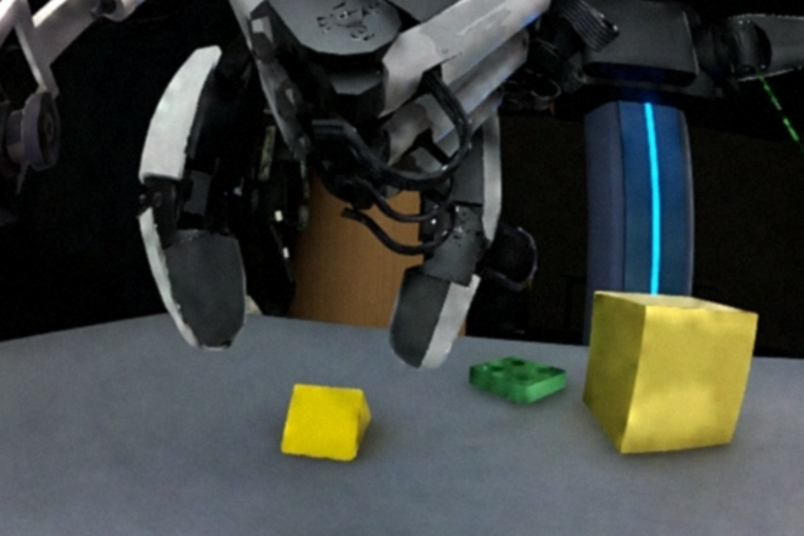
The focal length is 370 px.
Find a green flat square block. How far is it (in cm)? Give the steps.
Pixel: (485, 375)
Endpoints: (469, 367), (557, 389)
Size in the image = √((557 − 469)² + (389 − 367)²) = 91 px
True size ≈ 5.2 cm
Distance from the camera = focal length × true size / size in the image = 370 × 5.2 / 91 = 21.1 cm
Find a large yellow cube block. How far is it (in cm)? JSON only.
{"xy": [672, 361], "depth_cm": 11.5}
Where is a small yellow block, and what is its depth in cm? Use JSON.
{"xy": [340, 430], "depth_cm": 13.0}
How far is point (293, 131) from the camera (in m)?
0.078
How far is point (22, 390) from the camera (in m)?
0.126
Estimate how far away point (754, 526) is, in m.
0.064
